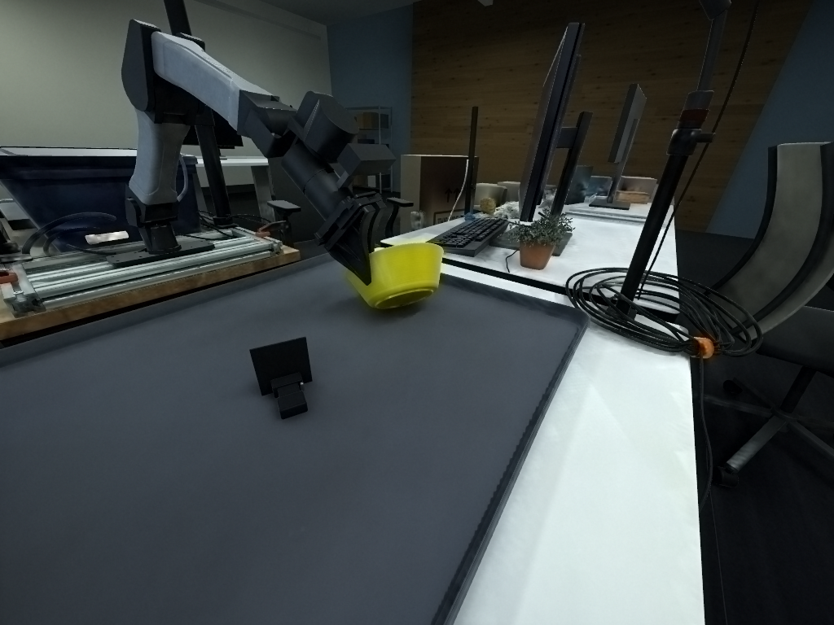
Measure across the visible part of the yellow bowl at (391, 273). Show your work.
Actual size ≈ 15.0 cm
Opposite edges: (354, 286), (441, 265)
Apparent size = sqrt((441 - 354)^2 + (286 - 265)^2) = 89 px
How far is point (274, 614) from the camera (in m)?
0.20
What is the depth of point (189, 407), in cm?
35.7
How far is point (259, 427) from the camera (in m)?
0.34
